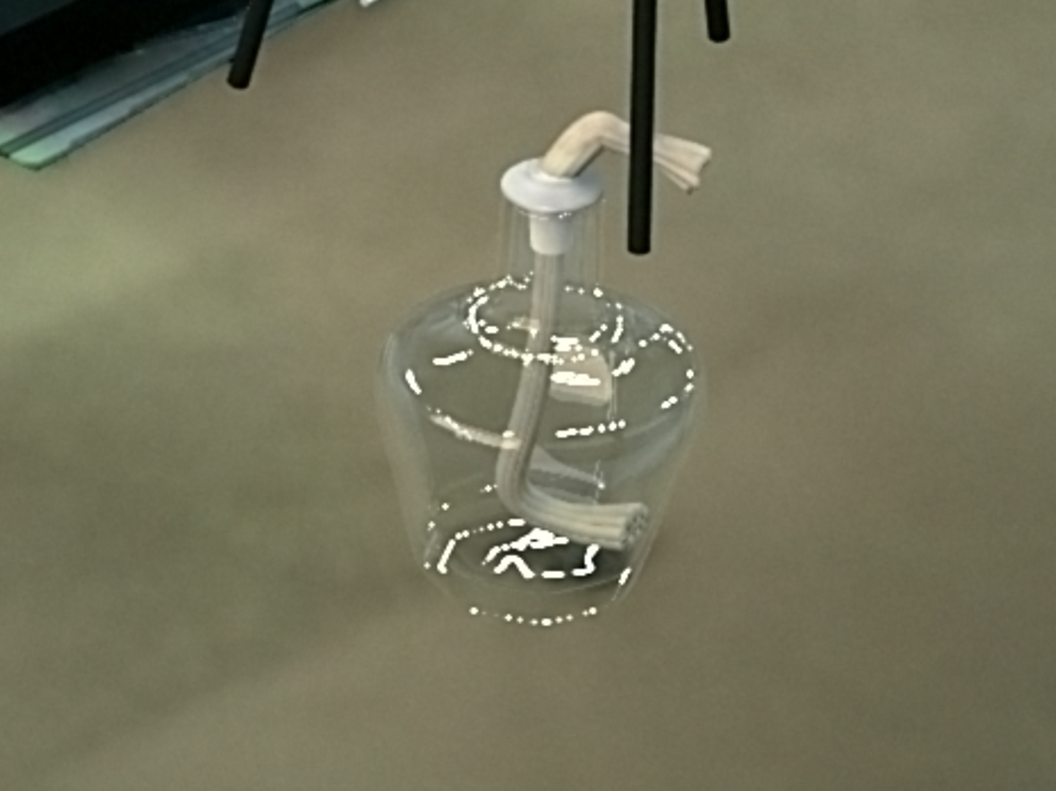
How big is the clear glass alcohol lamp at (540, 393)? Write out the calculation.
True size ≈ 9.4 cm
Edge pixels: (498, 222), (595, 611)
Size in pixels = sqrt((595 - 498)^2 + (611 - 222)^2) = 401 px
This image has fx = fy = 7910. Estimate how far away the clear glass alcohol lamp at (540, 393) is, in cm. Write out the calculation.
Depth = focal length * true size / size in pixels = 7910 * 9.4 / 401 = 185.4 cm
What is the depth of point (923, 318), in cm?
192.1
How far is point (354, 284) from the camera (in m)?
1.924
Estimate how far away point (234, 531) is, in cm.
182.0
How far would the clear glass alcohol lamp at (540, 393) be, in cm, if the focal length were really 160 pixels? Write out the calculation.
Depth = focal length * true size / size in pixels = 160 * 9.4 / 401 = 3.8 cm
